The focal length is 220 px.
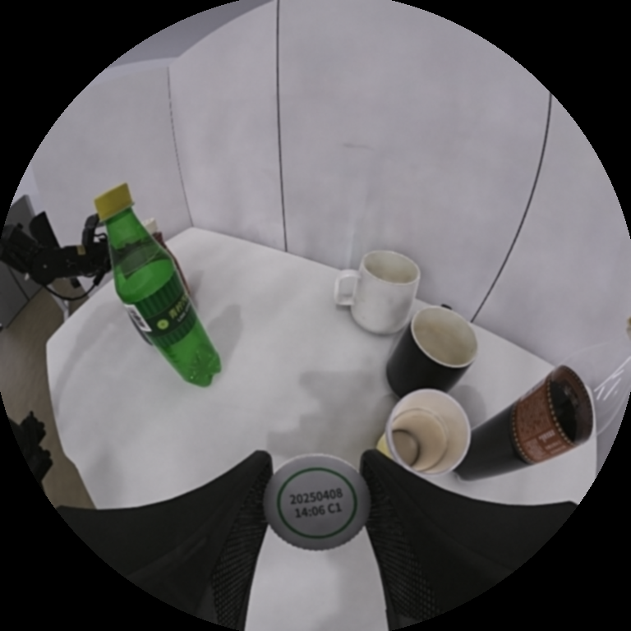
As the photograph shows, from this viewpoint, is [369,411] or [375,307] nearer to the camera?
[369,411]

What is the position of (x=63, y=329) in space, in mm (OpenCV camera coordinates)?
(-660, 36, 313)

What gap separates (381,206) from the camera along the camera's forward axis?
0.305m

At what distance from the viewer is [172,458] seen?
0.186m

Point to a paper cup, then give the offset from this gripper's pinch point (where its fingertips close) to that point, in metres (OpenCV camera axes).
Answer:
(443,431), offset (0.117, 0.051, 0.096)

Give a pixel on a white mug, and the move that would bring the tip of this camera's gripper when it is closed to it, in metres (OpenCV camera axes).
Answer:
[390,303], offset (0.095, -0.072, 0.206)

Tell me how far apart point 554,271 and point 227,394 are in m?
0.493

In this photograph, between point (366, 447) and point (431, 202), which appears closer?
point (366, 447)

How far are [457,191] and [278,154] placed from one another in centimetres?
30.2

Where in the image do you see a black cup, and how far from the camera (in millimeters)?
(420, 363), 195 millimeters

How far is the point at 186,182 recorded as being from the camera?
0.504m

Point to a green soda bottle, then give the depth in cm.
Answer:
(175,339), 18.2 cm

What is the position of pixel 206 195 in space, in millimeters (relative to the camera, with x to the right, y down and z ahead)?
(-296, -325, 498)

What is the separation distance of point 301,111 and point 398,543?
438mm

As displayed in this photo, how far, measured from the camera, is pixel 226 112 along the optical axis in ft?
0.988

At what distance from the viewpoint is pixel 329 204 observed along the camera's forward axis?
0.350 m

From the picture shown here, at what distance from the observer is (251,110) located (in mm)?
281

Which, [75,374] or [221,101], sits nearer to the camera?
[75,374]

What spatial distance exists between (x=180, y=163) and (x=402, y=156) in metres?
0.607

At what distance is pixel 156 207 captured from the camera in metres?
0.493

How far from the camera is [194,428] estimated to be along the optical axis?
0.217 metres

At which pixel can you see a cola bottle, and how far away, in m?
(497, 453), 0.111 m
